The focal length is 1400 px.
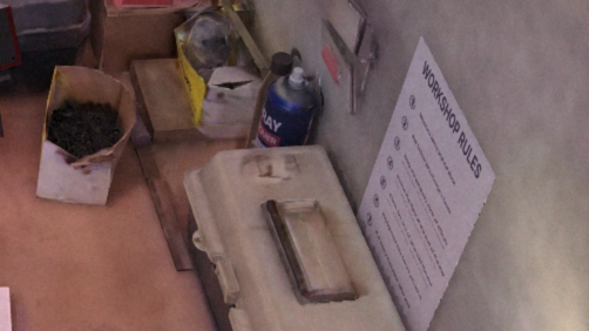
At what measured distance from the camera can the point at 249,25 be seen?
79.64 inches

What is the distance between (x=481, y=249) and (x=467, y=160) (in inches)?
3.55

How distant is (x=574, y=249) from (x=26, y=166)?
0.842 metres

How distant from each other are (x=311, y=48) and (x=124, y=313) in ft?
1.364

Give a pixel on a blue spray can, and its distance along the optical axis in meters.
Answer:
(284, 107), 1.748 meters

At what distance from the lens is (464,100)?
1.412 m

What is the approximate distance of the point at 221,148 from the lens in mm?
1924

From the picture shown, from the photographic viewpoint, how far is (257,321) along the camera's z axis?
154.4 cm

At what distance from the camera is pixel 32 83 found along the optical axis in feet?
6.271

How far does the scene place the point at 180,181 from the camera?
1861mm

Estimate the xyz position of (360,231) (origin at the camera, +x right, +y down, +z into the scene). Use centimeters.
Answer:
(7.7, 7.7, 163.8)

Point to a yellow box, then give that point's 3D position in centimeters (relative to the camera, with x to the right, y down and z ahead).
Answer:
(231, 63), at (-9.0, -14.6, 201.4)

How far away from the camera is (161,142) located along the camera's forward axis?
190.5 cm

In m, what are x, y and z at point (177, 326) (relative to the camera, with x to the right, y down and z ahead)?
(-0.140, 0.194, 1.678)

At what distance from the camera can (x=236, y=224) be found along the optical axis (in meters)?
1.618

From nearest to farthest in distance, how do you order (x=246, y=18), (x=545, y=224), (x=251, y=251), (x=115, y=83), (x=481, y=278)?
(x=545, y=224) < (x=481, y=278) < (x=251, y=251) < (x=115, y=83) < (x=246, y=18)

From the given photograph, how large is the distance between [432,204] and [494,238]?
13.3 centimetres

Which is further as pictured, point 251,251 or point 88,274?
point 88,274

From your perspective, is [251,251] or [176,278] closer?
[251,251]
